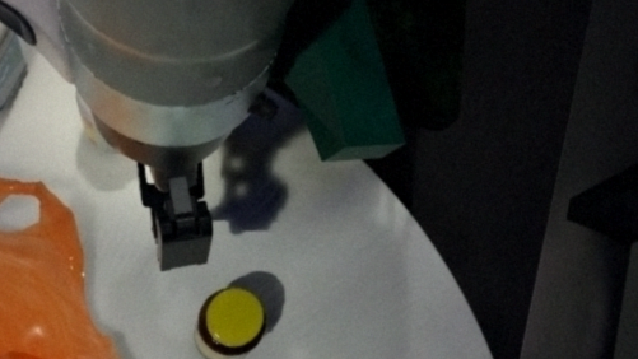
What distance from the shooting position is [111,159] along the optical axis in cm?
69.9

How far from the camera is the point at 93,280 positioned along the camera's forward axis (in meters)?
0.67

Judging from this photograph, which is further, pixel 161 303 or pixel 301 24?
pixel 161 303

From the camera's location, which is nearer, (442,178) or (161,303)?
(161,303)

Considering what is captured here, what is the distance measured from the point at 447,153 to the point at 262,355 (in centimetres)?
131.6

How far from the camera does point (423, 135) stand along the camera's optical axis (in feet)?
6.31

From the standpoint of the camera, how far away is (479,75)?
200.4 cm

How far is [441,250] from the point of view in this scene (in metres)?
1.85

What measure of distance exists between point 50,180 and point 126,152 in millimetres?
321

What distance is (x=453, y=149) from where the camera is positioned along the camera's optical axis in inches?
76.01

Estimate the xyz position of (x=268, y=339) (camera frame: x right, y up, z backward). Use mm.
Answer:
(-42, -133, -678)

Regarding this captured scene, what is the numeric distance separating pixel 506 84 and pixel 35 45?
5.822ft

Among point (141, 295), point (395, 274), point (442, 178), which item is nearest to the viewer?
point (141, 295)

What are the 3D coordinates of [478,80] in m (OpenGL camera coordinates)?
(0.393, 0.244, -1.999)

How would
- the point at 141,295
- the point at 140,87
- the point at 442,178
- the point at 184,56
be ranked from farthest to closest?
the point at 442,178 > the point at 141,295 > the point at 140,87 > the point at 184,56

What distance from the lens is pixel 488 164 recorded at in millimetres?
1939

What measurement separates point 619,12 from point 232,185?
173.4cm

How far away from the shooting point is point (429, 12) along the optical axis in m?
0.95

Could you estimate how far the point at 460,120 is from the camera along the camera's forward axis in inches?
77.04

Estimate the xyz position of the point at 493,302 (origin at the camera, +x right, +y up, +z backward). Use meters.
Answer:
(0.396, -0.279, -1.842)

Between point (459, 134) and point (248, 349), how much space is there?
142.6 cm

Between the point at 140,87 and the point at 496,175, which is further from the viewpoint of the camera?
the point at 496,175

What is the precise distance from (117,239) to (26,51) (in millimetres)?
189
